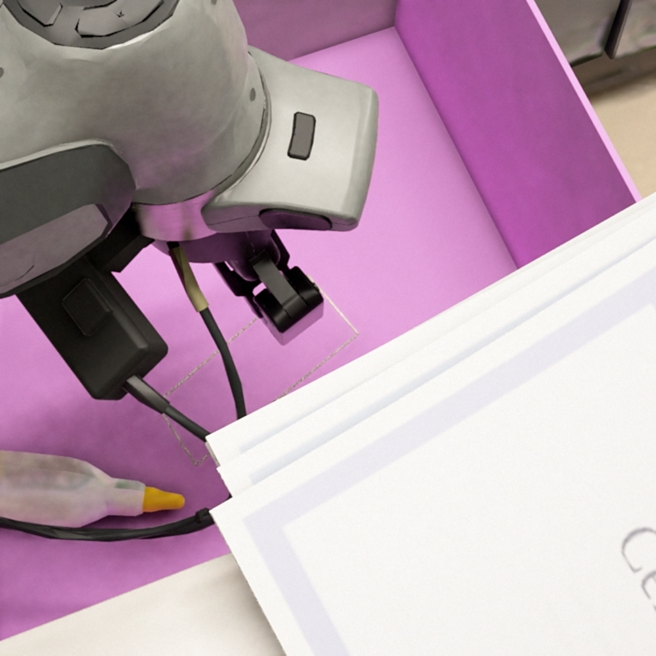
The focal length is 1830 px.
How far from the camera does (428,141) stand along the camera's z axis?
118.3cm

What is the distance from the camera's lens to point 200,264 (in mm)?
1139

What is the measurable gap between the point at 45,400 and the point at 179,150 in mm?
410

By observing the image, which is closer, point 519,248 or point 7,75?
point 7,75

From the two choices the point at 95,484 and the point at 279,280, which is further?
the point at 95,484

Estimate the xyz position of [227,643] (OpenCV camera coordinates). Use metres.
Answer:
(-0.039, 0.123, 0.715)

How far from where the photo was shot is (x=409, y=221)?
1.158 m

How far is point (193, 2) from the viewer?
66.1 centimetres

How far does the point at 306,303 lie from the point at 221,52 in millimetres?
209

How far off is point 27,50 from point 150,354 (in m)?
0.184

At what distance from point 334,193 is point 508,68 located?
0.282 m

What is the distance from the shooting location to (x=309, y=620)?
0.670 metres

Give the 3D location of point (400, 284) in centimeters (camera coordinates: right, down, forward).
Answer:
(4.5, -2.7, 114.0)

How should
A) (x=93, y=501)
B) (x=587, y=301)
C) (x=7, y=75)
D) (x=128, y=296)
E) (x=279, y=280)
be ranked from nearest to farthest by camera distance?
(x=7, y=75) → (x=587, y=301) → (x=128, y=296) → (x=279, y=280) → (x=93, y=501)

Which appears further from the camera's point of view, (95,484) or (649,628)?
(95,484)

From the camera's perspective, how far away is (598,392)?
701 millimetres

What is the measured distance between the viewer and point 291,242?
3.767 ft

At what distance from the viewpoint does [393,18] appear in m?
1.208

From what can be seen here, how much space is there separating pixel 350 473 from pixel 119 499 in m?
0.392

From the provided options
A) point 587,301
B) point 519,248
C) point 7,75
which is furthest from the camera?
point 519,248

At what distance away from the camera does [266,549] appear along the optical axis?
0.673 metres

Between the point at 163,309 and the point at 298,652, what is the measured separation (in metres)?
0.485

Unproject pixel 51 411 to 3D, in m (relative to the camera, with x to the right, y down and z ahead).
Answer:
(-0.165, 0.050, 1.094)
